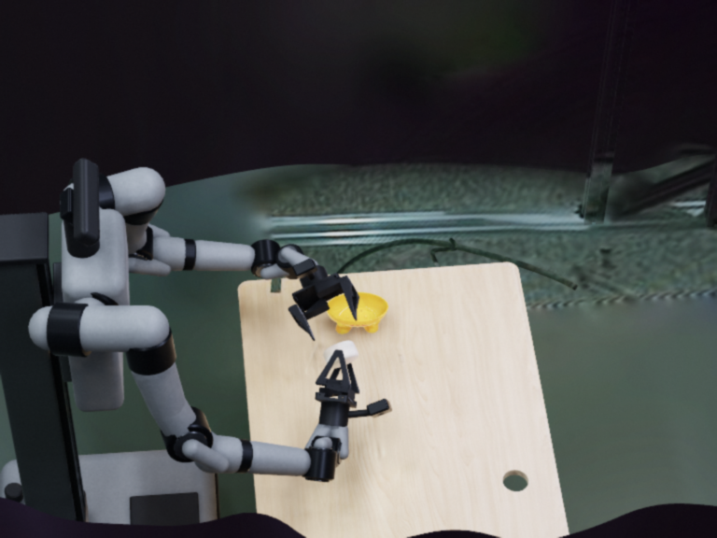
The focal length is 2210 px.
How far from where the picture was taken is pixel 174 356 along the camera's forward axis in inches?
154.96

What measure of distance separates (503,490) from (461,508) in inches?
3.69

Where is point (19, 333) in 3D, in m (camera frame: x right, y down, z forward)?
(-0.630, 0.120, 4.101)

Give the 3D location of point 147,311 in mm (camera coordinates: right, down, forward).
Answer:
(-372, 75, 3885)

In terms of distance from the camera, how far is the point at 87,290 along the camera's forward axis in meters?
3.95

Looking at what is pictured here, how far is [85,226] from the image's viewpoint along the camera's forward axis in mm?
3840

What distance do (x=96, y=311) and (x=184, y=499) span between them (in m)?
1.01

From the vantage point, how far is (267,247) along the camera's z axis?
4488 mm

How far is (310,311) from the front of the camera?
442.3 cm

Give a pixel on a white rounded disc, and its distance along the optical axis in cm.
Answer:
(346, 349), 429.3 cm

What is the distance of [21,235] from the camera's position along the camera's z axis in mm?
3961

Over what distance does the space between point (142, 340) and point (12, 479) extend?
1.11 meters

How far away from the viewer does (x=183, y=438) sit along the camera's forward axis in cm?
403.1

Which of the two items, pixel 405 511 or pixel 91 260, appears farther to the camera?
pixel 405 511

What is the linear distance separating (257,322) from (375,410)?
43.1cm

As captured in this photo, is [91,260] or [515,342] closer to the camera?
[91,260]

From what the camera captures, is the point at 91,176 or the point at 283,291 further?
the point at 283,291

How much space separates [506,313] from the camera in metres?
4.61
